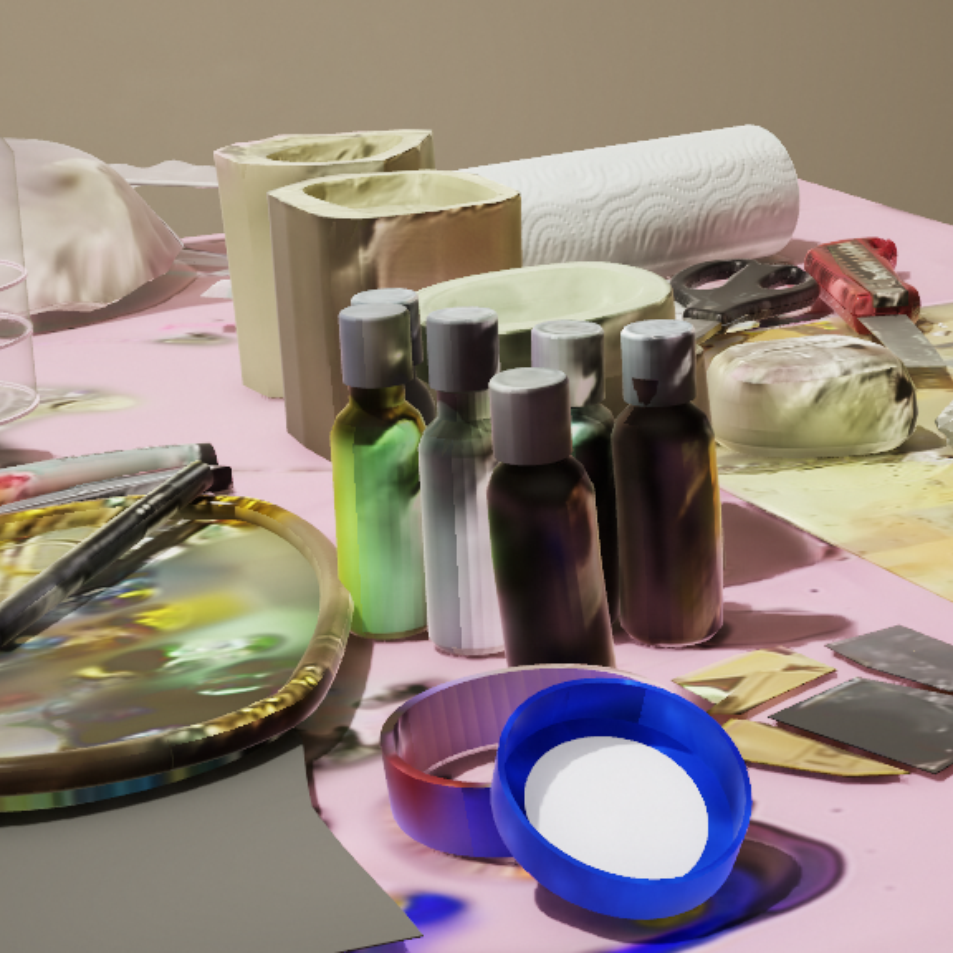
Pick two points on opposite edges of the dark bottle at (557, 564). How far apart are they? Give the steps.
Actual size ≈ 2.9 cm
Edges: (493, 573), (600, 559)
Apparent size = √((600 − 493)² + (573 − 559)²) = 108 px
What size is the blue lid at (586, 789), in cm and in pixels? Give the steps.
Actual size ≈ 5.7 cm
Edges: (494, 766), (747, 829)
Apparent size = √((747 − 494)² + (829 − 766)²) = 261 px
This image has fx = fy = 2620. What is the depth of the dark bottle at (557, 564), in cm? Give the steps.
Distance = focal length × actual size ÷ apparent size = 2620 × 2.9 ÷ 108 = 70.4 cm
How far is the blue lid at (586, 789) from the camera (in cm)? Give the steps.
Distance = focal length × actual size ÷ apparent size = 2620 × 5.7 ÷ 261 = 57.2 cm
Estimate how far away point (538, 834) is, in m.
0.566
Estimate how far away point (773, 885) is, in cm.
58.8
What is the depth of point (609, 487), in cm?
74.0
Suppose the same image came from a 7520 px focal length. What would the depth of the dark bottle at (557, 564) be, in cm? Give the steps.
Distance = focal length × actual size ÷ apparent size = 7520 × 2.9 ÷ 108 = 201.9 cm
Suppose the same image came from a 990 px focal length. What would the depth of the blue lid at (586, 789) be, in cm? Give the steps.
Distance = focal length × actual size ÷ apparent size = 990 × 5.7 ÷ 261 = 21.6 cm
